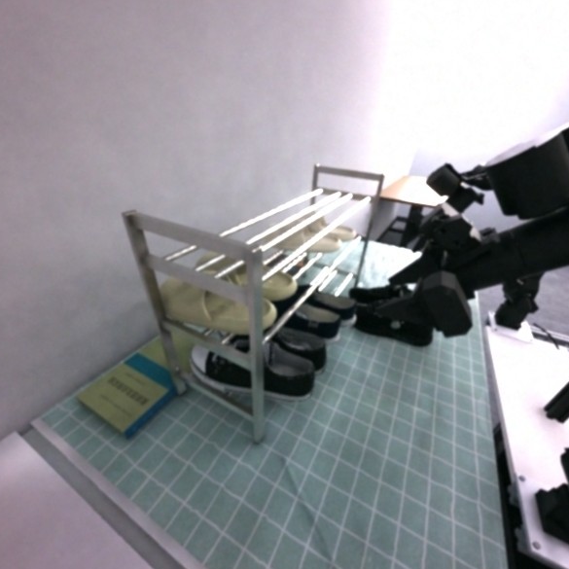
**What's the distance from my viewpoint to the metal shoe rack at pixel (223, 287) in cm? Say it as you would aloud.**
thirty-five centimetres

**How much distance separates the camera from pixel (276, 217) in cm? Say it as you would aloud.**
one hundred eleven centimetres

**which is nearer, pixel (182, 394) or pixel (49, 248)**
pixel (49, 248)

**Which has the lower depth value, pixel (351, 517) or pixel (351, 439)?**
pixel (351, 517)

**What distance is pixel (196, 499) from the camera at in cm? Say it as you would aloud.**
forty-two centimetres

**Estimate depth: pixel (62, 194). Measure in cm. Say it as you would aloud.**
forty-seven centimetres

**how far away is pixel (351, 439) from the metal shoe rack at pixel (223, 287)
Measure in cm. Say it as you would aloud.**
forty-one centimetres

